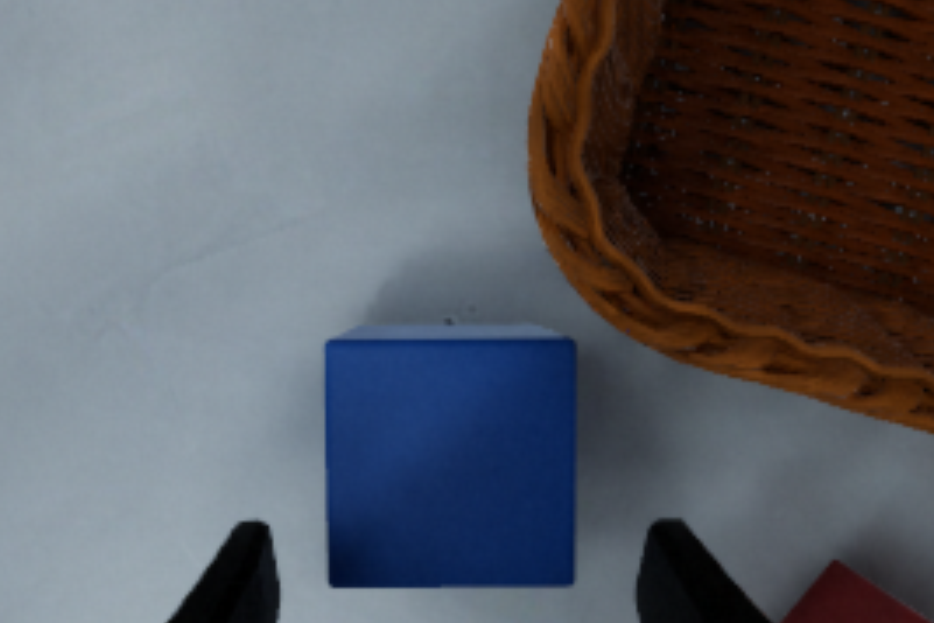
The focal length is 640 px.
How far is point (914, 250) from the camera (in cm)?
15.7
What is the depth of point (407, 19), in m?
0.168
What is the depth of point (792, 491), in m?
0.174
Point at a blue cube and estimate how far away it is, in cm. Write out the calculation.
Location: (407, 425)
Opposite edges: (451, 326), (451, 587)
Size in pixels = 587 − 326 = 261 px
True size ≈ 5.1 cm
Distance from the camera = focal length × true size ÷ size in pixels = 640 × 5.1 ÷ 261 = 12.5 cm
